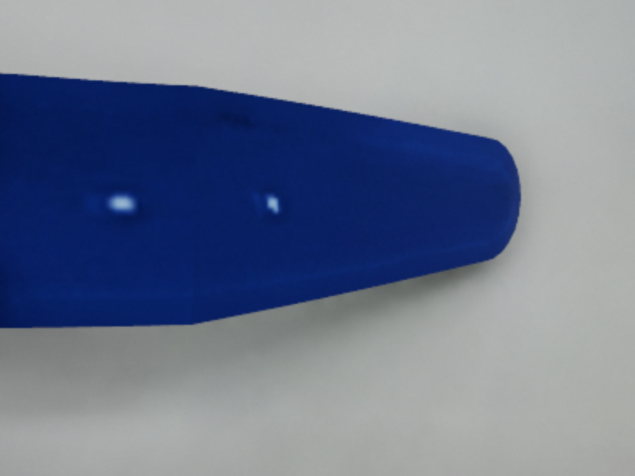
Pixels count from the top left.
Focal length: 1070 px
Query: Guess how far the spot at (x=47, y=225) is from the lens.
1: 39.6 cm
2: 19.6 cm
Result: 2
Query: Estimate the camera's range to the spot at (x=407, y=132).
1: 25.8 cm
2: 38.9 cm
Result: 1
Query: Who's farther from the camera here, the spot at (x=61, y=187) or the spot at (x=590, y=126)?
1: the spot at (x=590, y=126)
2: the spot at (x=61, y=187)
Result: 1
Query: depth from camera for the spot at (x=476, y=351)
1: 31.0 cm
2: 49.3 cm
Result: 1
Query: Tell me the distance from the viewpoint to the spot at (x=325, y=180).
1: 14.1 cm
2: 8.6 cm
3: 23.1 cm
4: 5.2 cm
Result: 3
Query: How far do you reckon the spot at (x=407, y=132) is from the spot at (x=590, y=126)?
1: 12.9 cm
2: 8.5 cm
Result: 2
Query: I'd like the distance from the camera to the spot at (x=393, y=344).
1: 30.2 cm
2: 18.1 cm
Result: 1
